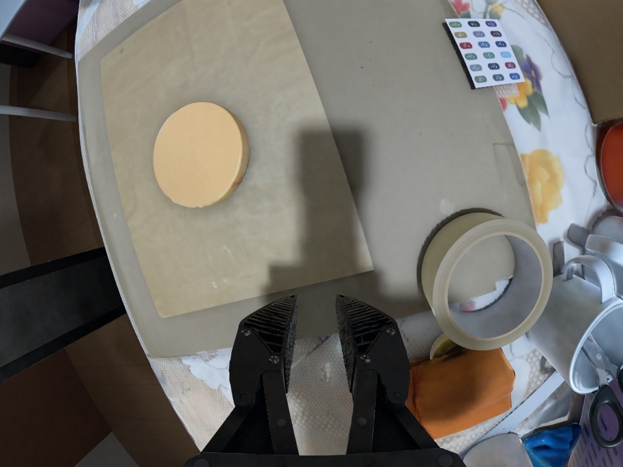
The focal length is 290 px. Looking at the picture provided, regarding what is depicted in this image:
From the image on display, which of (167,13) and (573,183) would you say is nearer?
(573,183)

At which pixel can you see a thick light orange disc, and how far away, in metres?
(196, 148), 0.227 metres

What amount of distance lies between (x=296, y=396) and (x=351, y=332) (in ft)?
0.60

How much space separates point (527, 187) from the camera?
200 mm

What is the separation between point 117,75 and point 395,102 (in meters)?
0.30

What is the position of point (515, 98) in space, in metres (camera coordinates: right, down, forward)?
(0.172, -0.114, 0.189)

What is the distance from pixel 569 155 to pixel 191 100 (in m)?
0.35

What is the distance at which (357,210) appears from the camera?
0.23 meters

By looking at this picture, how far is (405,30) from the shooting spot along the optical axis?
7.74 inches

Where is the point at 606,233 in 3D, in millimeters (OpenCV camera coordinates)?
(258, 0, 165)

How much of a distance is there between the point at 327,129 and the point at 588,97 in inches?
9.97

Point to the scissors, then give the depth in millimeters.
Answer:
[608, 367], 130 millimeters

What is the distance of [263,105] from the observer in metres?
0.23

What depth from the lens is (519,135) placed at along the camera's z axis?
0.19 metres

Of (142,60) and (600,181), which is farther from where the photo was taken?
(142,60)

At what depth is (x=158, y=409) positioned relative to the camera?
1.38 m

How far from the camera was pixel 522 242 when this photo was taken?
0.569 ft

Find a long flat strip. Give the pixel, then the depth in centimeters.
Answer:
(516,419), 22.7 centimeters

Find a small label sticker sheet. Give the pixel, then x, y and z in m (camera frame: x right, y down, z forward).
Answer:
[485,38], at (0.147, -0.165, 0.180)

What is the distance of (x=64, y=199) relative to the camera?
50.38 inches

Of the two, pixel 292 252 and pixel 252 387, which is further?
pixel 292 252
